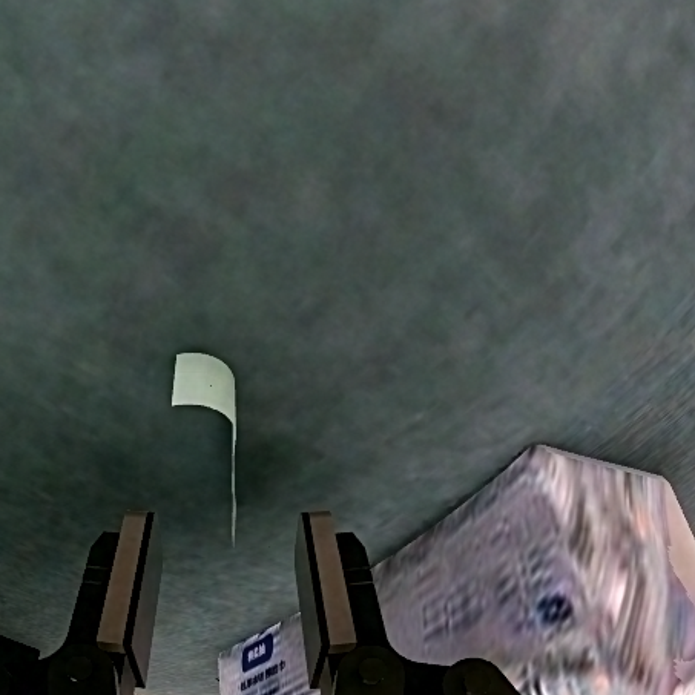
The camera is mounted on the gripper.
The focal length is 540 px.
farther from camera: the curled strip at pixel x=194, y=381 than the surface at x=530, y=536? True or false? False
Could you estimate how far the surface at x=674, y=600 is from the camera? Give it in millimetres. 140 millimetres
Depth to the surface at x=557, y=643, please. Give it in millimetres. 133 millimetres
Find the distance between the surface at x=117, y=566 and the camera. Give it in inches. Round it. 4 inches
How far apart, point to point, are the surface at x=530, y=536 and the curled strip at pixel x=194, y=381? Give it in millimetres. 113 millimetres
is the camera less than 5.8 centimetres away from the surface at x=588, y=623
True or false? False
